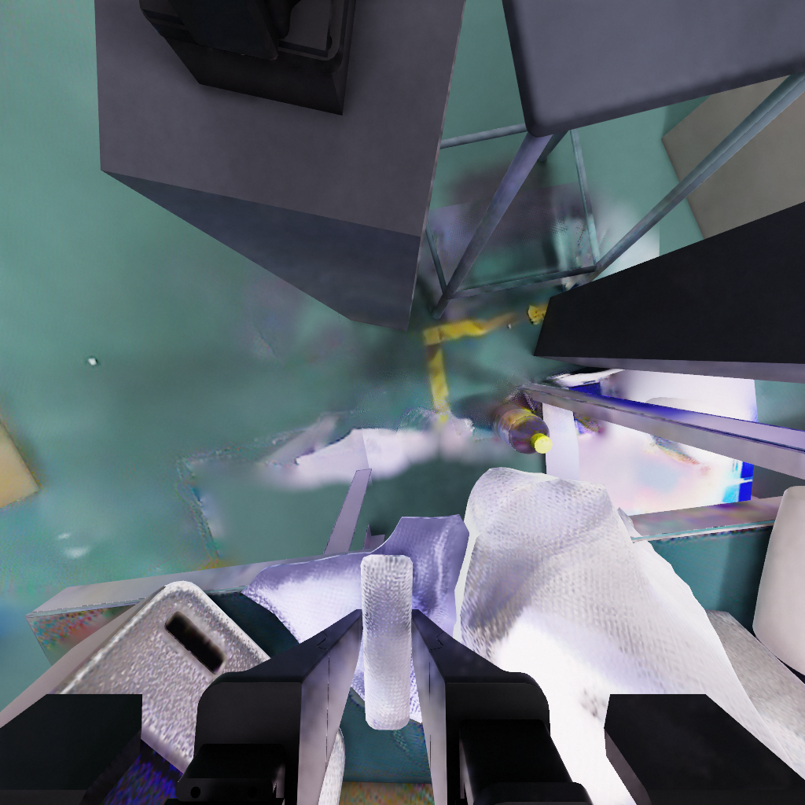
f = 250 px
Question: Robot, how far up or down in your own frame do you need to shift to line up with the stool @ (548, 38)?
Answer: Up by 408 mm

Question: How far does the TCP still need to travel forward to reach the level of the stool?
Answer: 17 mm

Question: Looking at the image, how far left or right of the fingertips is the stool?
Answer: Right by 123 mm

